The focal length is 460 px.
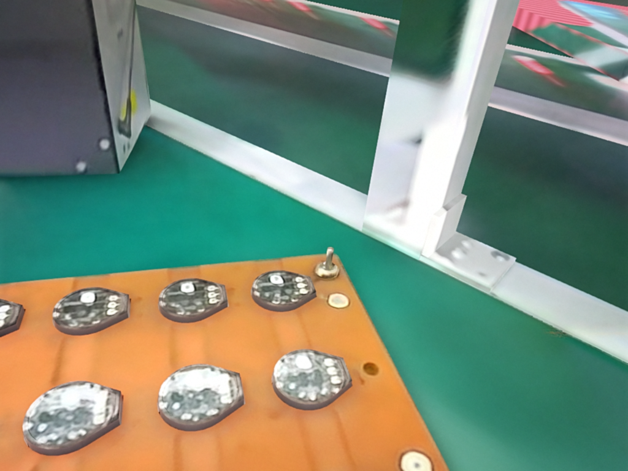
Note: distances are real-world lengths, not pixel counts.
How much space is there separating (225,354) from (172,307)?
3.3cm

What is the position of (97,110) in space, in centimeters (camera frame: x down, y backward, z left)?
(-7.9, -29.3, 13.7)

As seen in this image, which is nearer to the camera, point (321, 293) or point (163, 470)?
point (163, 470)

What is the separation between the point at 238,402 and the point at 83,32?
230mm

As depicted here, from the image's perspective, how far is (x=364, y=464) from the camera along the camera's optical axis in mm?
148

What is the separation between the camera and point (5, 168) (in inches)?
11.75

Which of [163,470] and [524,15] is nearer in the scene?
[163,470]

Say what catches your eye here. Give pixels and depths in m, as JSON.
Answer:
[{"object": "round circuit board assembly", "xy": [66, 432], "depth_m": 0.145}]

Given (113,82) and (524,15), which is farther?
(524,15)

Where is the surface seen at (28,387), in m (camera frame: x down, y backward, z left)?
(0.053, -0.160, 0.098)

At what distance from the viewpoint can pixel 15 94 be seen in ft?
0.904

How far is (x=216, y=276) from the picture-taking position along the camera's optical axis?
0.218 meters

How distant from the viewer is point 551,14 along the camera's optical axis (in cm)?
102.5

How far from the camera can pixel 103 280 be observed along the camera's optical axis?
0.209 meters

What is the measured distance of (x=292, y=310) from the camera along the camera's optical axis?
20.5 cm

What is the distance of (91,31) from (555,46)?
905 mm

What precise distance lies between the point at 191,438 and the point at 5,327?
88mm

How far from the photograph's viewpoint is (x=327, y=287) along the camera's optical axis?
0.720 feet
